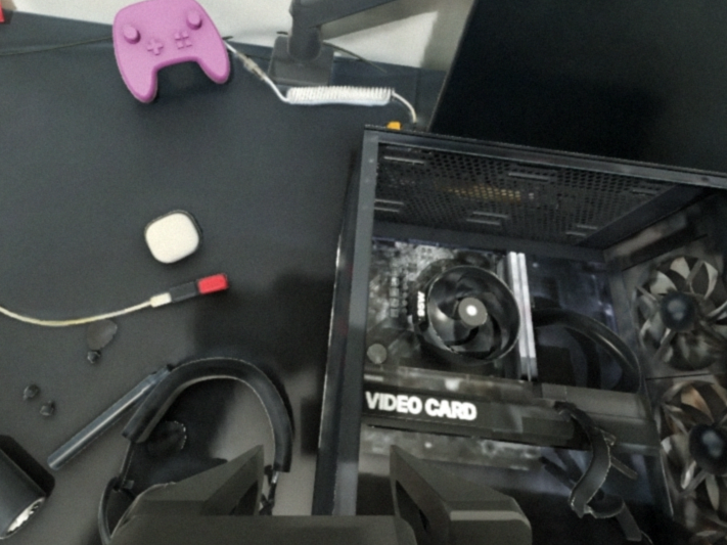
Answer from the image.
<question>Depth to the red usb drive at (x=203, y=288), please.</question>
<answer>45.3 centimetres.</answer>
<question>Which object lies further away from the lens, pixel (x=501, y=63) or pixel (x=510, y=216)?</question>
<answer>Pixel (x=510, y=216).</answer>
<question>Checking: how far is the slim black cylinder at (x=56, y=456) from the red usb drive at (x=203, y=288)?</question>
<answer>20.3 centimetres.</answer>
<question>Let me know the depth of the slim black cylinder at (x=56, y=456).</question>
<answer>37.7 centimetres.</answer>
<question>What's the spatial distance between pixel (x=501, y=63) and pixel (x=465, y=468)?</question>
<answer>39.6 centimetres.</answer>
<question>What's the z-distance of pixel (x=12, y=58) from the camera?</question>
<answer>50.9 centimetres.</answer>
<question>Compare pixel (x=465, y=468) with pixel (x=158, y=143): which one is closer to the camera?</question>
<answer>Pixel (x=465, y=468).</answer>
